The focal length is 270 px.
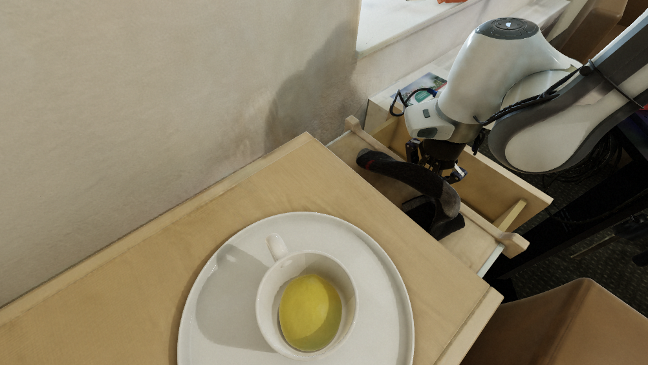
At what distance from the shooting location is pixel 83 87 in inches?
12.66

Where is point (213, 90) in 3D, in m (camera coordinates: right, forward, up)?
(-0.182, 0.439, 0.152)

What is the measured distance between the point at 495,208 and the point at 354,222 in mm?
397

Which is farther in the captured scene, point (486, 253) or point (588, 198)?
point (588, 198)

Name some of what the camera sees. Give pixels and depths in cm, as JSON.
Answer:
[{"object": "yellow lemon", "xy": [304, 317], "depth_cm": 25.7}, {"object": "black sock", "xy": [436, 210], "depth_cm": 40.0}]

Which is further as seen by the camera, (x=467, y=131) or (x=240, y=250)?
(x=467, y=131)

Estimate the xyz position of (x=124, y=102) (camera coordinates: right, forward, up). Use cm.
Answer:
(-27.2, 36.2, 10.9)

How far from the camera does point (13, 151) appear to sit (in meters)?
0.32

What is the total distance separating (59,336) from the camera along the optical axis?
30.6 cm

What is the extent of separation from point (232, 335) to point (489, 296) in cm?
32.3

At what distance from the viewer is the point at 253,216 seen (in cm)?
40.5

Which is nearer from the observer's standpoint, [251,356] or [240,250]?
[251,356]

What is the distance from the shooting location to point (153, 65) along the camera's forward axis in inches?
14.09

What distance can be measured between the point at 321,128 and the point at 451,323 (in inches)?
20.87

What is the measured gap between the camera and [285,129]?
0.62 m

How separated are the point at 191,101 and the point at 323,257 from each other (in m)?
0.33

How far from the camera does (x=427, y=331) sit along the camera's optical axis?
0.32 meters

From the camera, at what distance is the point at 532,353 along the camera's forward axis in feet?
1.20
